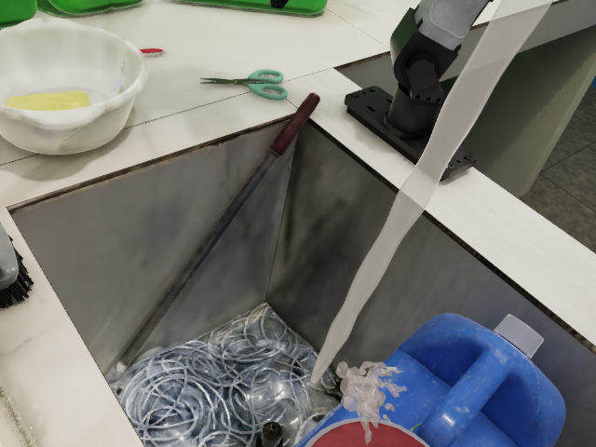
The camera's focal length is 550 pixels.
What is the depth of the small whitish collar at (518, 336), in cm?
52.6
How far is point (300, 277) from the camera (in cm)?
91.4
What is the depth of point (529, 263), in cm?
63.2
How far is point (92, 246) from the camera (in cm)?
68.0
